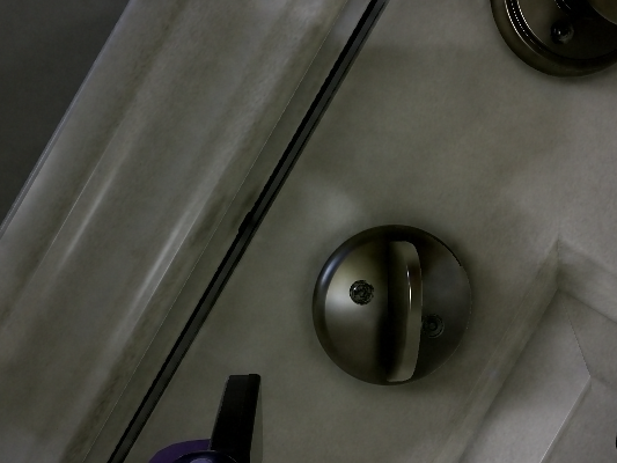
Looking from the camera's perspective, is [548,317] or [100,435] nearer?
[100,435]

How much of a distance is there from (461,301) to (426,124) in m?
0.070

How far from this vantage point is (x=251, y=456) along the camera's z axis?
0.123 m

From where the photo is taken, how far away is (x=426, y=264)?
240 millimetres

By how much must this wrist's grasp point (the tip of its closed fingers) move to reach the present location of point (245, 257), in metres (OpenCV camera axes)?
(-0.055, -0.032, 0.074)

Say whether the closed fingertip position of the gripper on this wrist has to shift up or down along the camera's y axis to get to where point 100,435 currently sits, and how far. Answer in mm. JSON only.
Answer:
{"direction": "down", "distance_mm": 35}

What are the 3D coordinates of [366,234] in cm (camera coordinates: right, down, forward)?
(2.2, 0.1, 24.0)

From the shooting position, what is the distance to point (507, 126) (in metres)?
0.251

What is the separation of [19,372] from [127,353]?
0.115 feet

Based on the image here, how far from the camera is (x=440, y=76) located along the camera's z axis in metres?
0.246

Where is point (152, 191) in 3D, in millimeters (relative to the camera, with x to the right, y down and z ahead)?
(-53, -14, 219)

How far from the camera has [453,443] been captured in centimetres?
26.4

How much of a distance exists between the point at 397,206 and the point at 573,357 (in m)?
0.100

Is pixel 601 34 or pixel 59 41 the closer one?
pixel 59 41

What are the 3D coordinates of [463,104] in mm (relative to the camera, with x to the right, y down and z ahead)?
(60, -49, 248)

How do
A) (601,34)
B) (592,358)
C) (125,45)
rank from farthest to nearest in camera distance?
(592,358)
(601,34)
(125,45)

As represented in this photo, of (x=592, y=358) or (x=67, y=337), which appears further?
(x=592, y=358)

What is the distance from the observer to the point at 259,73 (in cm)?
22.2

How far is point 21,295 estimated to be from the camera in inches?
8.45

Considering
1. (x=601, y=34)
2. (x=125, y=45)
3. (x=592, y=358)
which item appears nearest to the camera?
(x=125, y=45)

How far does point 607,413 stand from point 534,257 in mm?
75

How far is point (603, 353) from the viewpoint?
0.881ft

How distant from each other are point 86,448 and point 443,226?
0.155m

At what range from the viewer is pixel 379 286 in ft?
0.779

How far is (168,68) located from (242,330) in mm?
99

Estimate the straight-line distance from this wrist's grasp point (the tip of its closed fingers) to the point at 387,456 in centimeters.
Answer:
10.0

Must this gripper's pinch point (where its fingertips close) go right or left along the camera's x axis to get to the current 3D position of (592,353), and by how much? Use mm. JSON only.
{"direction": "right", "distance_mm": 88}
